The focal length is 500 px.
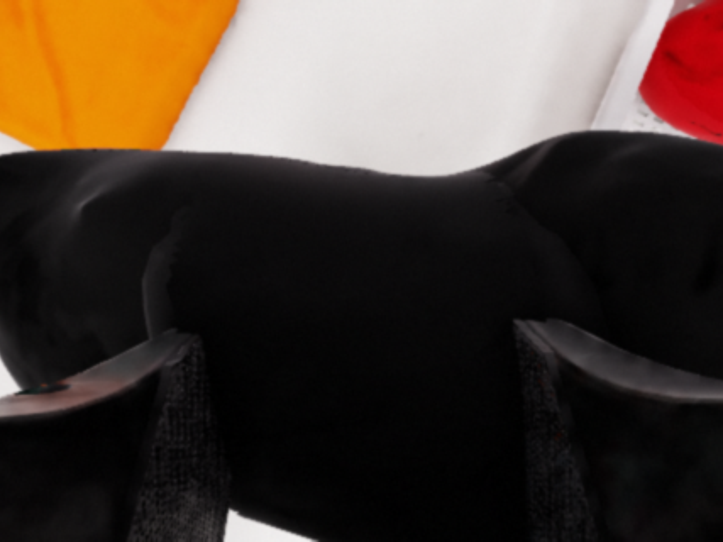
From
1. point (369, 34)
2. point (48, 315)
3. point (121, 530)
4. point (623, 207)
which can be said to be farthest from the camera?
point (369, 34)

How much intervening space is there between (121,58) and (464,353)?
1.250ft

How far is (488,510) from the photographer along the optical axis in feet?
0.354

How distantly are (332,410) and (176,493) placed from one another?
1.38 inches

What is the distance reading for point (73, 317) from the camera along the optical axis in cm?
12.2

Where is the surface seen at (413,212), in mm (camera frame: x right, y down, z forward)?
(14, -15, 133)

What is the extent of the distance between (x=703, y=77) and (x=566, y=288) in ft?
1.056

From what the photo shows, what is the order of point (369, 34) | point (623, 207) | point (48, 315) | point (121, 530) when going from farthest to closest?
point (369, 34) → point (48, 315) → point (623, 207) → point (121, 530)

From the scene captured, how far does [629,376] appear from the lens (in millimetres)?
72

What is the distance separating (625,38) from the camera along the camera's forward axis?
419 millimetres

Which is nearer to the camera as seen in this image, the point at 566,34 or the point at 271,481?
the point at 271,481

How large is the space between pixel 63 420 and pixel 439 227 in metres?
0.089

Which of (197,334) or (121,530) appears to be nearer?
(121,530)

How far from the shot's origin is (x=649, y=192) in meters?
0.102

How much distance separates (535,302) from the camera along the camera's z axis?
4.07 inches

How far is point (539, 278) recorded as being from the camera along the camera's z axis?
0.108 m

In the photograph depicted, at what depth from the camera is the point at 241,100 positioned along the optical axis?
0.410m

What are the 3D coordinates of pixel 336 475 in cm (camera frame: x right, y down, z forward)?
(-0.6, 4.7, 11.6)

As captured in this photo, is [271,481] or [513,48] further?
[513,48]

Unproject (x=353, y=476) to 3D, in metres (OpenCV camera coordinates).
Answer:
(-0.002, 0.047, 0.115)

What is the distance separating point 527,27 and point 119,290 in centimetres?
41.0

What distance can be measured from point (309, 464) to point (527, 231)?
0.074m

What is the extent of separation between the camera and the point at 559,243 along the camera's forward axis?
0.365 ft
